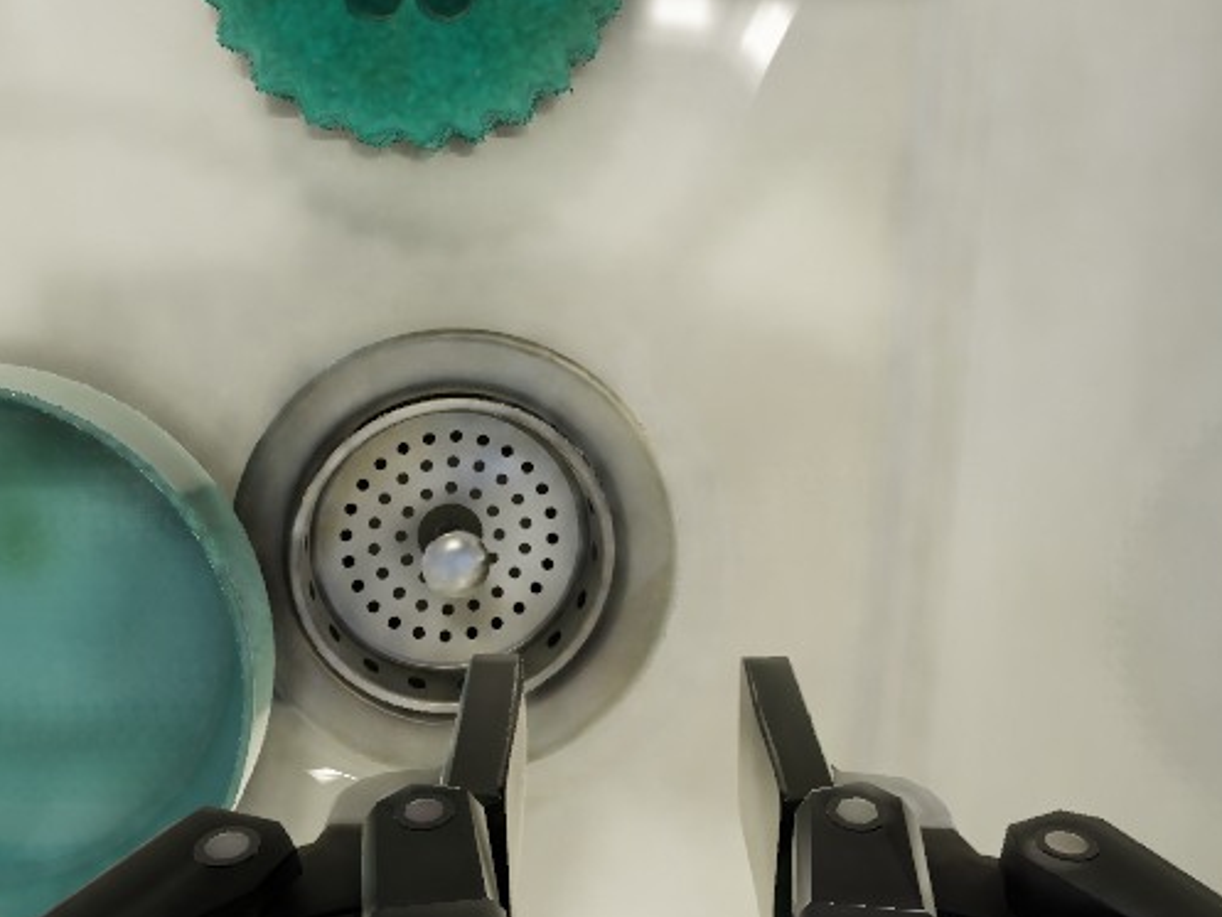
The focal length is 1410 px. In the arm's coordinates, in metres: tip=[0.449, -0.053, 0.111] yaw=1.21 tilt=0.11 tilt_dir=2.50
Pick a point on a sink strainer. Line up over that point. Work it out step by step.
Sink strainer: pixel (419, 512)
Going straight down, the gripper lands at: (589, 467)
Gap right in the image ≈ -0.045 m
Gap up in the image ≈ -0.015 m
Image right, in the arm's axes = (cos(yaw), sin(yaw)) = (cos(1.21), sin(1.21)) = (0.353, 0.936)
Image up, in the arm's axes = (-sin(yaw), cos(yaw)) = (-0.936, 0.353)
Move = gap right × image right + gap up × image up = -0.045 × (0.353, 0.936) + (-0.015) × (-0.936, 0.353) = (-0.002, -0.047) m
Target = tip + move = (0.449, -0.053) + (-0.002, -0.047) = (0.447, -0.100) m
Length of the move = √((-0.002)² + (-0.047)²) = 0.047 m
Lined up already (within 0.02 m)? 0.047 ≥ 0.02, so no
